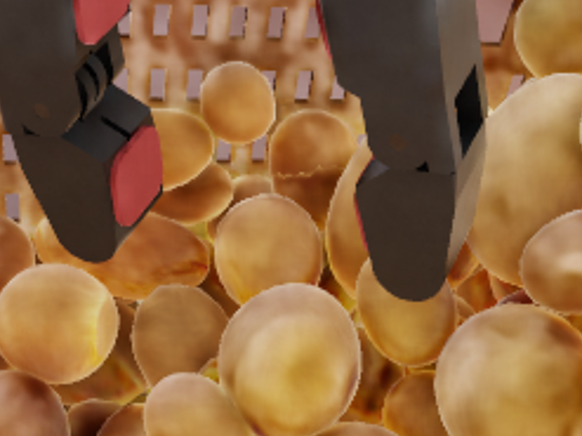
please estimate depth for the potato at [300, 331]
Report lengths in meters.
0.553 meters.
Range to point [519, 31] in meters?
0.624 meters.
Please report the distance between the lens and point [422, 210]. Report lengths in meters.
0.490 meters.
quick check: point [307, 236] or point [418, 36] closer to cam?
Point [418, 36].
